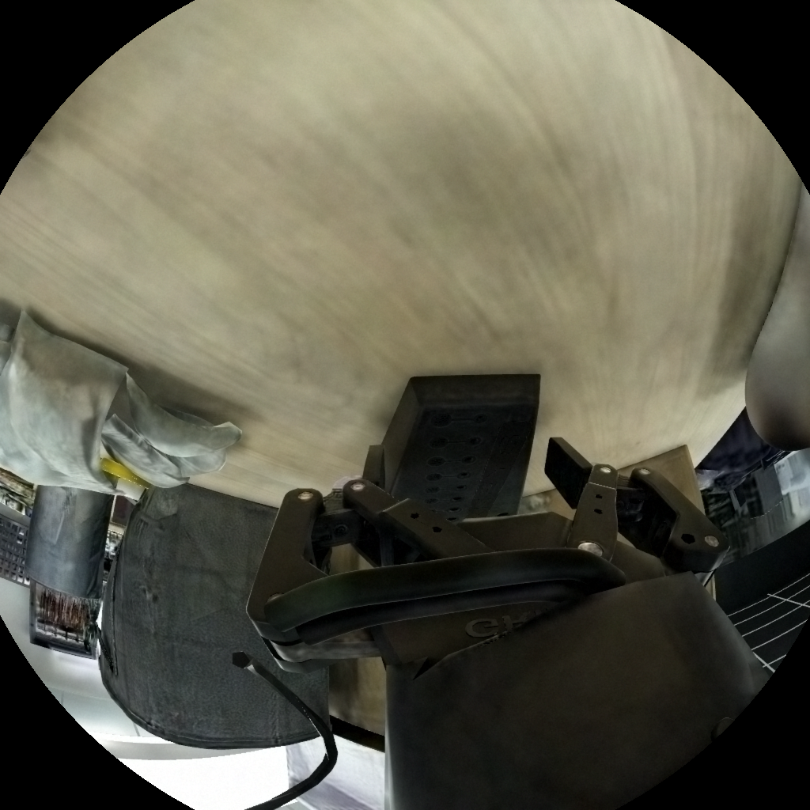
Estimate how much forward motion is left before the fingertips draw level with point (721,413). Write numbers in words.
One centimetre
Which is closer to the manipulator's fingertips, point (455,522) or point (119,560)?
Point (455,522)
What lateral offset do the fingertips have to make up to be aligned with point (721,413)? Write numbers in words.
Twenty-five centimetres to the right
